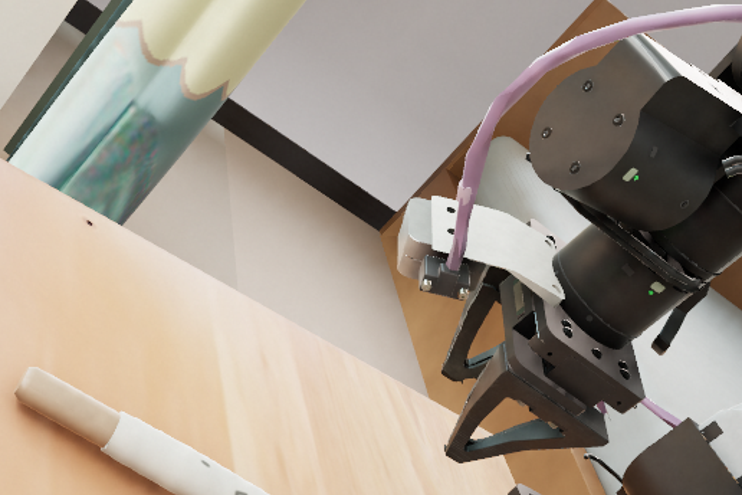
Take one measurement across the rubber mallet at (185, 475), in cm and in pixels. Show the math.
Real span ≈ 2.5 cm
Edges: (175, 493), (198, 453)
Span in pixels = √((198 − 175)² + (493 − 453)²) = 46 px
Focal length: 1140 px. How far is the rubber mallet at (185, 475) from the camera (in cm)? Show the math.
Depth = focal length × real span / span in pixels = 1140 × 2.5 / 46 = 62.0 cm
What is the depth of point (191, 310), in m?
0.806
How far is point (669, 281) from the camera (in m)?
0.526
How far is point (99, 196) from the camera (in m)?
1.461
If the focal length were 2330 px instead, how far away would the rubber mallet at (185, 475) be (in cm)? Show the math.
Depth = focal length × real span / span in pixels = 2330 × 2.5 / 46 = 126.6 cm
